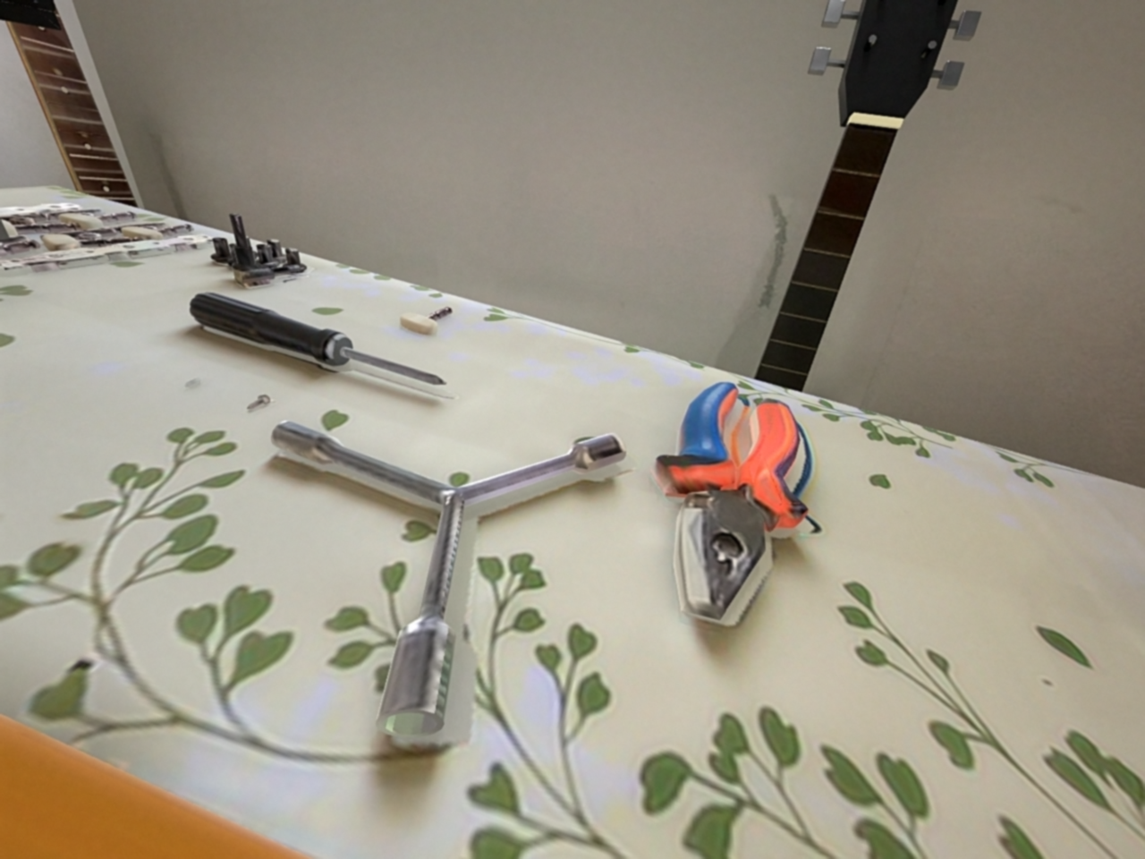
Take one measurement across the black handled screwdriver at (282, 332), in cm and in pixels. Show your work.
Actual size ≈ 13.2 cm
Edge pixels: (189, 303), (446, 383)
Size in pixels = sqrt((446 - 189)^2 + (383 - 303)^2) = 269 px
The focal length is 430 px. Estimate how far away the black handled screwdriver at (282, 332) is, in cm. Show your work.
Distance from the camera = focal length * actual size / size in pixels = 430 * 13.2 / 269 = 21.1 cm
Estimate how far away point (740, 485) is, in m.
0.181
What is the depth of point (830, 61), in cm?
39.2
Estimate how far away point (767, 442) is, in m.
0.206
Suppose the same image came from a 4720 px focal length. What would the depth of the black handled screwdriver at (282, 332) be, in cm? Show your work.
Distance from the camera = focal length * actual size / size in pixels = 4720 * 13.2 / 269 = 231.6 cm
